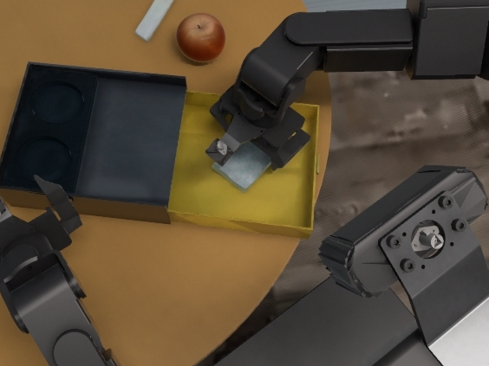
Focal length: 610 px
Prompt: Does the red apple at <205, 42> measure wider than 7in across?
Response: no

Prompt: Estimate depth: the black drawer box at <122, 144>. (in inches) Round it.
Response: It's about 35in away.

